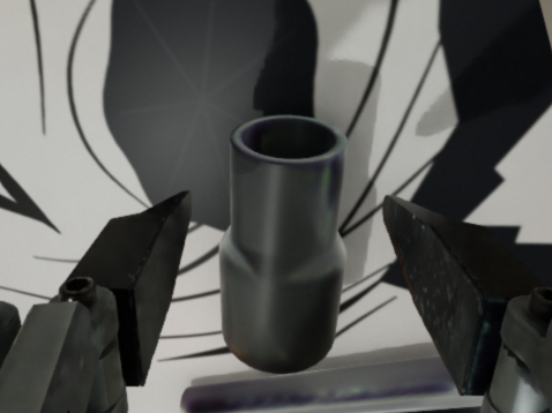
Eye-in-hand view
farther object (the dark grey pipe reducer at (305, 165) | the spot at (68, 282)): the dark grey pipe reducer at (305, 165)
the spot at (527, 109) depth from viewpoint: 13.8 cm
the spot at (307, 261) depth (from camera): 13.7 cm
